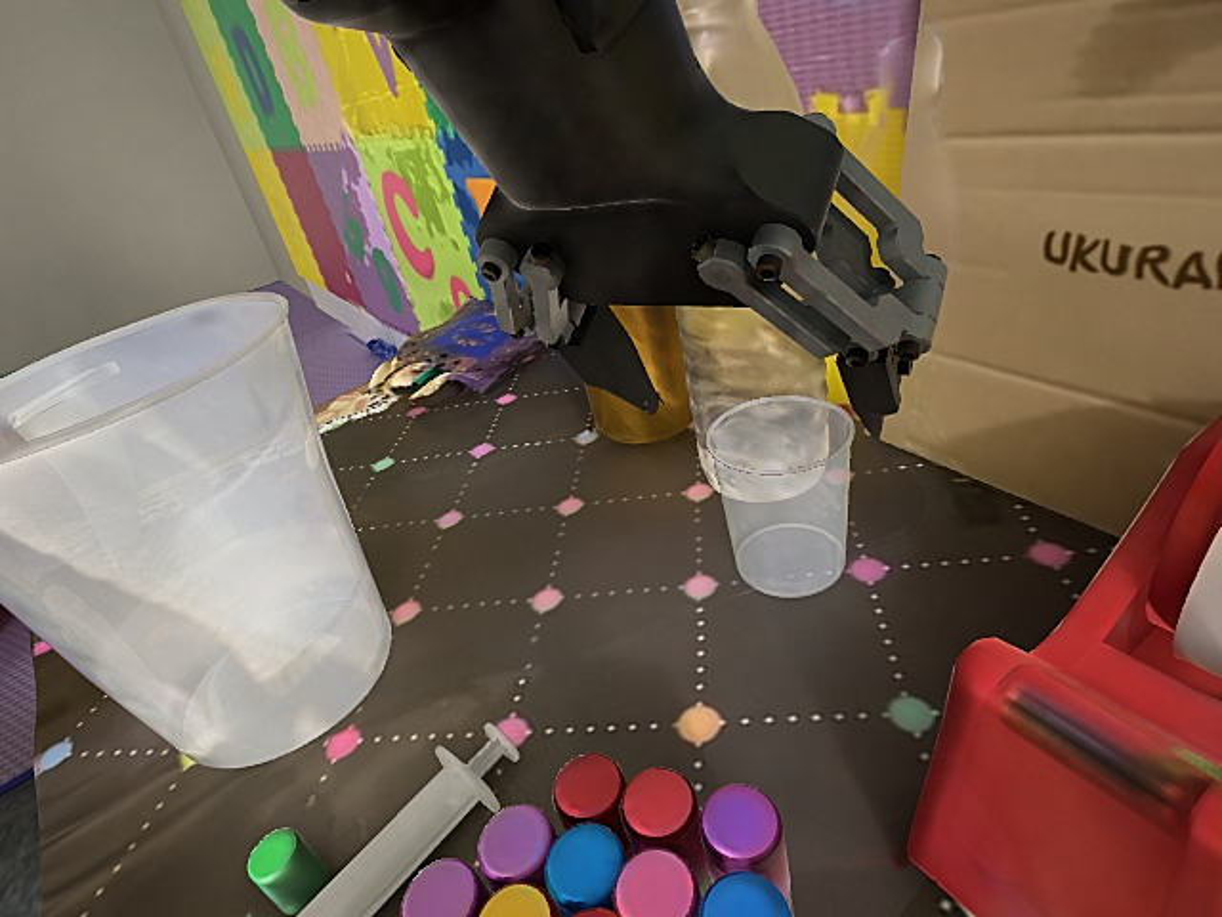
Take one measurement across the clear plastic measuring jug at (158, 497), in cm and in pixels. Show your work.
Real size: about 18.3 cm
Edges: (106, 334), (244, 765)
Size in the image = sqrt((244 - 106)^2 + (765 - 334)^2) = 453 px
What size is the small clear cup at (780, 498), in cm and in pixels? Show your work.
Real size: about 8.6 cm
Edges: (780, 395), (780, 597)
Size in the image = 597 - 395 = 202 px
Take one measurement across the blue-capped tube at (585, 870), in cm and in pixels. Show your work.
Real size: about 1.6 cm
Edges: (544, 870), (620, 870)
Size in the image = 620 - 544 = 76 px
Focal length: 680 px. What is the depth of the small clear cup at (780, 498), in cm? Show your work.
Distance = focal length * real size / size in the image = 680 * 8.6 / 202 = 29.0 cm
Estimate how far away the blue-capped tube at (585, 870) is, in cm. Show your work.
Distance = focal length * real size / size in the image = 680 * 1.6 / 76 = 14.3 cm
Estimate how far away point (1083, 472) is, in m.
0.280
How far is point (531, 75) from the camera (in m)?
0.112
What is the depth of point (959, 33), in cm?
27.3
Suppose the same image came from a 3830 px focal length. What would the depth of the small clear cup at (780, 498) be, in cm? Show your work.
Distance = focal length * real size / size in the image = 3830 * 8.6 / 202 = 163.1 cm
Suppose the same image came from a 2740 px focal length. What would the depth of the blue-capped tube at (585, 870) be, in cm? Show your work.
Distance = focal length * real size / size in the image = 2740 * 1.6 / 76 = 57.7 cm
